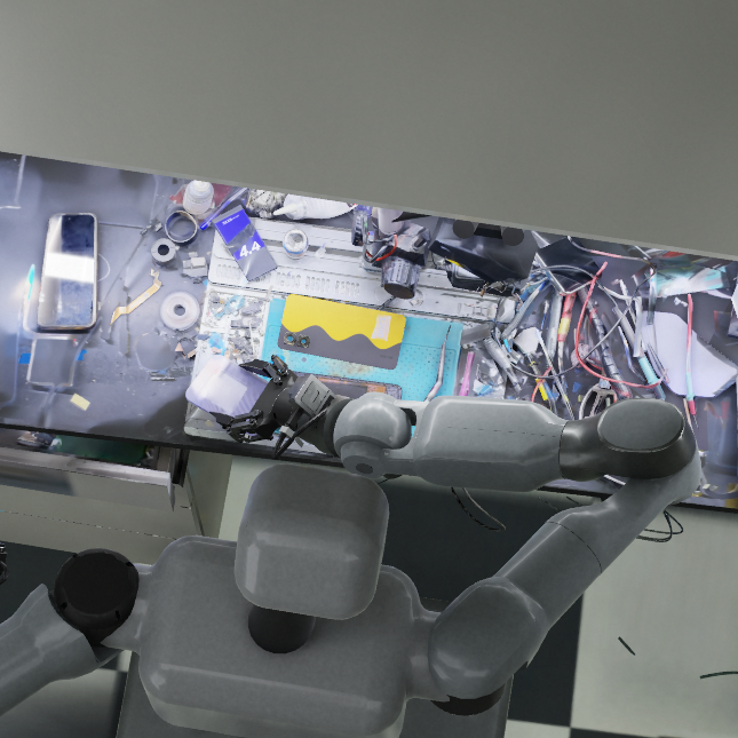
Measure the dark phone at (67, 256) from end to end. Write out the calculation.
Actual span ≈ 16.3 cm
Opposite edges: (66, 329), (68, 212)
Apparent span = √((68 − 66)² + (329 − 212)²) = 117 px
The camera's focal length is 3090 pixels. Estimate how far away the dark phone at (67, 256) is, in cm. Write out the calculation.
Depth = focal length × actual span ÷ apparent span = 3090 × 16.3 ÷ 117 = 430.5 cm
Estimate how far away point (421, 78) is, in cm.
372.9
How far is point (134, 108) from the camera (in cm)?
374.3
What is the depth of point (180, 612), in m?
3.50
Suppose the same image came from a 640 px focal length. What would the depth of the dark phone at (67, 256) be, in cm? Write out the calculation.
Depth = focal length × actual span ÷ apparent span = 640 × 16.3 ÷ 117 = 89.2 cm
